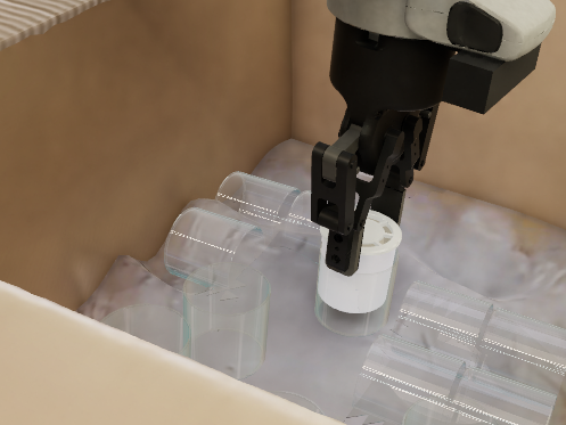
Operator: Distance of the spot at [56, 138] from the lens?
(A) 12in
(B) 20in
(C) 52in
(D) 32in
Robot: (B) 20in
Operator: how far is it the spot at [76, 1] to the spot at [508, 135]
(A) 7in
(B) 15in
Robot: (B) 15in
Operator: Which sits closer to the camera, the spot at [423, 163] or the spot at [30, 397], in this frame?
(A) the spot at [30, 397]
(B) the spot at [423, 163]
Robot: (A) the spot at [30, 397]
